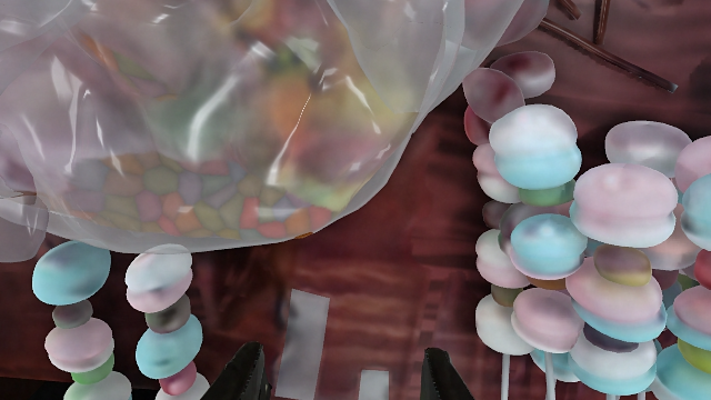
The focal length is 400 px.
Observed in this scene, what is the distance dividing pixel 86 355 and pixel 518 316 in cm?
19.2

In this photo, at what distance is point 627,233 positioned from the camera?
0.411 feet

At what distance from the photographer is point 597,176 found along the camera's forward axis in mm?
134

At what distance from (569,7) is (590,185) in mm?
76

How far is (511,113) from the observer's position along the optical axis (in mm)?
142

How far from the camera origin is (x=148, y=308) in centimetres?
16.5

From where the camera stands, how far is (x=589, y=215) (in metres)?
0.14

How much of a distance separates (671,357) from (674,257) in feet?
0.16

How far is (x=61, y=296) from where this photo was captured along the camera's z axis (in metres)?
0.17

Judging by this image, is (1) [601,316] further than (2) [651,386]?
No

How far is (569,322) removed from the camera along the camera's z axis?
6.03 inches

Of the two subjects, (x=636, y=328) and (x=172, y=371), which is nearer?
(x=636, y=328)

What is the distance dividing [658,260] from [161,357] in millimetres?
202

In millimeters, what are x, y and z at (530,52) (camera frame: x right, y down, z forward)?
(68, -57, 154)

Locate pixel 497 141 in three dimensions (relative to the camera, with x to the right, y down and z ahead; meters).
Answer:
(0.051, -0.021, 0.143)

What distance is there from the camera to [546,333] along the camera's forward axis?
15.7cm
